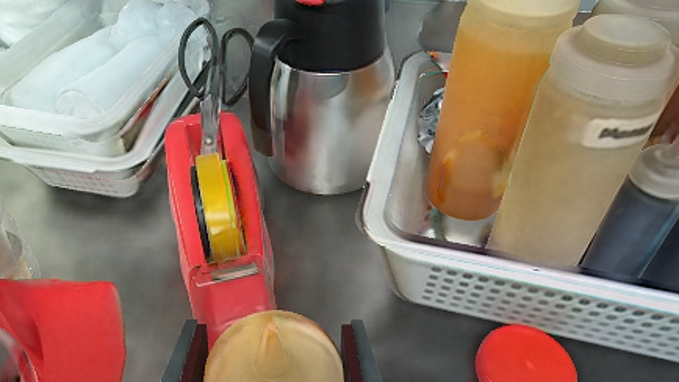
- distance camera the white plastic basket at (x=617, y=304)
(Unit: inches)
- 13.6in
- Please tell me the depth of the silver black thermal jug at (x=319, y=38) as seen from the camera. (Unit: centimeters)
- 40.8cm
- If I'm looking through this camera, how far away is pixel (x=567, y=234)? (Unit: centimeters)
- 34.8cm
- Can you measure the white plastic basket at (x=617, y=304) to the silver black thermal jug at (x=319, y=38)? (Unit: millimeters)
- 278mm
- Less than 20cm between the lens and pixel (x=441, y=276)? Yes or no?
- no
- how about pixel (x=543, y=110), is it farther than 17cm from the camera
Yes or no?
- yes
